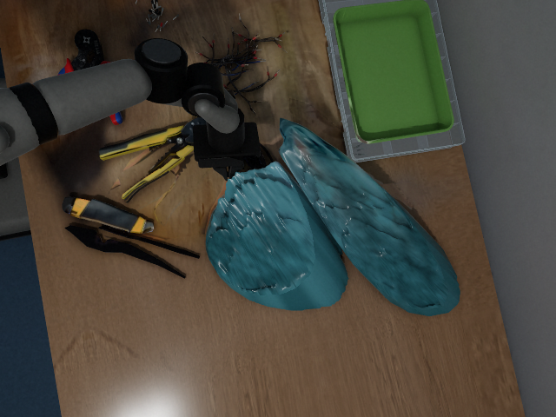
Q: Is the point at x=112, y=102 nearer to the point the photo was taken from than the point at x=131, y=178?
A: yes
Q: I need the actual distance from the teal elongated mound at x=319, y=168 to the green tray at x=378, y=58, not the on-screen one. Give it in centimetres. Number only.
A: 25.1
Q: At what distance from the camera does the green tray at x=378, y=58 appear in centimetres? Number only.
A: 76.3
